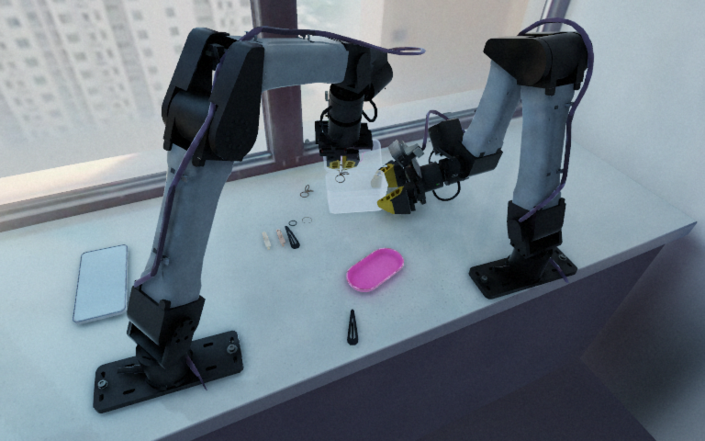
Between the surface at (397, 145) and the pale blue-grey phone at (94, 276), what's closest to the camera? The pale blue-grey phone at (94, 276) is nearer.
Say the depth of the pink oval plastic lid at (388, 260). Approximately 0.804 m.
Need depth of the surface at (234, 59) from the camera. Its depth is about 0.440 m.
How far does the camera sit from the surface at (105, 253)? Maybe 0.780 m.
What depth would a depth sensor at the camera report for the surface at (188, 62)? Maybe 0.467 m.
